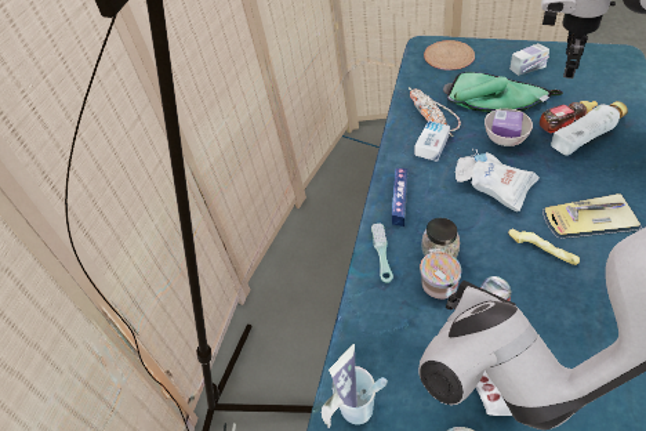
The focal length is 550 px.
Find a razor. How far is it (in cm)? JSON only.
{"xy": [588, 212], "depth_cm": 130.1}
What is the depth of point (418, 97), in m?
1.627
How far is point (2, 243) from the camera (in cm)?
105.4
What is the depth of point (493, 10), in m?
2.214
